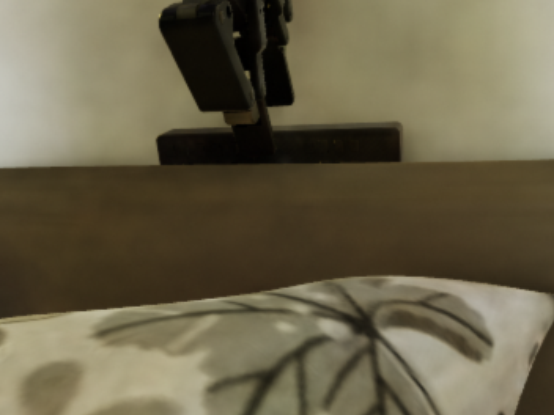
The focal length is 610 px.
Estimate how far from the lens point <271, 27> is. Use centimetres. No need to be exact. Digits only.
37
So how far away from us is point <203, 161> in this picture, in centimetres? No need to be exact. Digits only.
40
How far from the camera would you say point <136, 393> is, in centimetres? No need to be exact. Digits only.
15
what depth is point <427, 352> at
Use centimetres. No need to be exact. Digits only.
19
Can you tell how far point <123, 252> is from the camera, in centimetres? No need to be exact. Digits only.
33
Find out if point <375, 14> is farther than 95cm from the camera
No
